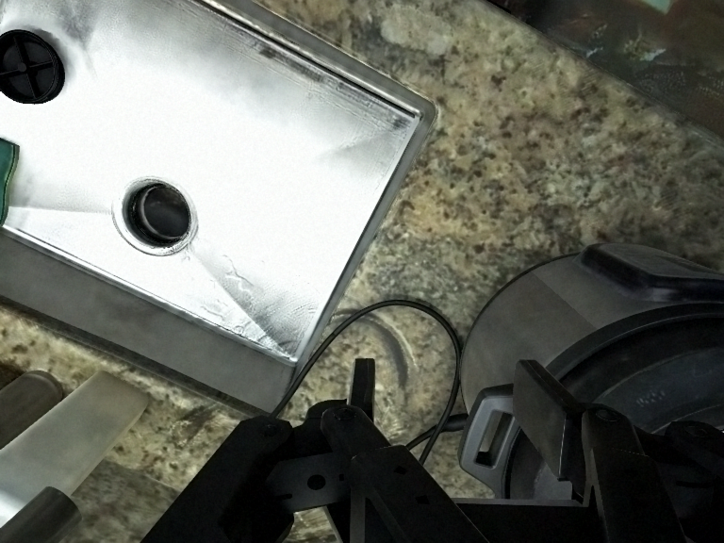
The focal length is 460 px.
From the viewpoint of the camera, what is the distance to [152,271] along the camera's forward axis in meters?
0.635

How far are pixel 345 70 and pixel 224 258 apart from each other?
0.290m

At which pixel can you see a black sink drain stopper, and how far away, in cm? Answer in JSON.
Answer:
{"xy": [27, 59], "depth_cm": 55.2}

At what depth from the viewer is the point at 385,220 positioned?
450mm

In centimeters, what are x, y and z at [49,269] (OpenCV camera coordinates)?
(-40.5, -0.3, 59.4)

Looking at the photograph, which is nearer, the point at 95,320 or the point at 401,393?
the point at 401,393

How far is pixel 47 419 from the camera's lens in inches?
16.46

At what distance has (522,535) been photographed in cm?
8.4

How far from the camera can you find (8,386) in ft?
1.562

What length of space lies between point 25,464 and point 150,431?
6.19 inches

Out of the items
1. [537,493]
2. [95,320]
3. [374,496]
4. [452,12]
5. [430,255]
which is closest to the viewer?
[374,496]

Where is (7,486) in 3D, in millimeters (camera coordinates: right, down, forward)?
(-272, 165, 352)

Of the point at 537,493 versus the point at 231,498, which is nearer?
the point at 231,498

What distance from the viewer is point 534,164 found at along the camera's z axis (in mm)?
429

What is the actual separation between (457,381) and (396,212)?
18.4cm

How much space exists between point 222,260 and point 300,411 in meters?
0.240

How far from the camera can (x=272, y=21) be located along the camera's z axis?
0.484m

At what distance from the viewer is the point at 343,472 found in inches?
4.54
